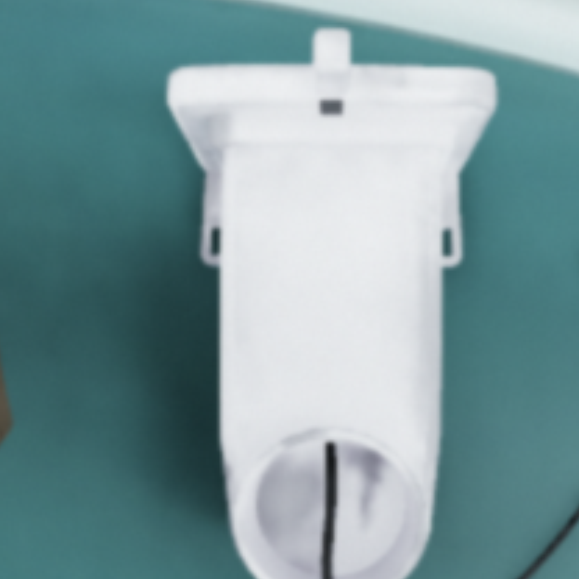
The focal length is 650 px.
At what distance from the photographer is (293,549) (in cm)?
17.6

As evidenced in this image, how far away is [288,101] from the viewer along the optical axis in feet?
0.532

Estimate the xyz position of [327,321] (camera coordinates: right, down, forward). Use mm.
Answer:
(10, 8, 166)

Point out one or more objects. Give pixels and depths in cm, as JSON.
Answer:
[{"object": "white plastic housing", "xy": [385, 160], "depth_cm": 17.1}]

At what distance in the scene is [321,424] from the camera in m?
0.163

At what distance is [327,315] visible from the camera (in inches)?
6.53

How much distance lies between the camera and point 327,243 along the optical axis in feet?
0.553

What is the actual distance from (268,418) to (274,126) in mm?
76

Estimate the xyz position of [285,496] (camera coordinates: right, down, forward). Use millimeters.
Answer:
(-2, 59, 180)

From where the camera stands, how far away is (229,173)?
0.569 feet

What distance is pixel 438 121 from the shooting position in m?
0.166

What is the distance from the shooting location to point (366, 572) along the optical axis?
16.8 cm
